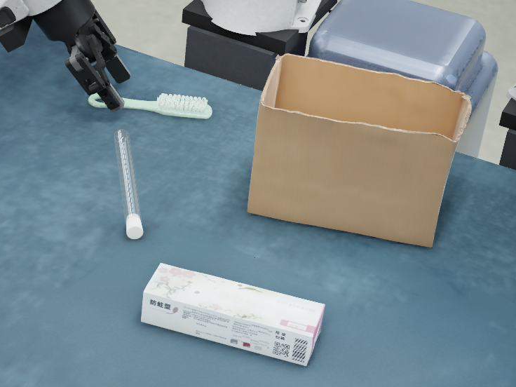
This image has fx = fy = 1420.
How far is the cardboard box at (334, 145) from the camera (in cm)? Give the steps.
Real size ≈ 23.0 cm
Edges: (256, 130), (449, 167)
Size in the image = √((449 − 256)² + (167 − 130)²) = 197 px
Depth = focal length × real size ÷ size in the image = 1420 × 23.0 ÷ 197 = 165.8 cm
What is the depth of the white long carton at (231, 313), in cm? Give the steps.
Real size ≈ 19.5 cm
Edges: (143, 291), (318, 336)
Size in the image = √((318 − 143)² + (336 − 291)²) = 181 px
Depth = focal length × real size ÷ size in the image = 1420 × 19.5 ÷ 181 = 153.0 cm
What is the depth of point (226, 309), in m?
1.52
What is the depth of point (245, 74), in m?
2.11
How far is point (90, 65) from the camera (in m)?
1.81
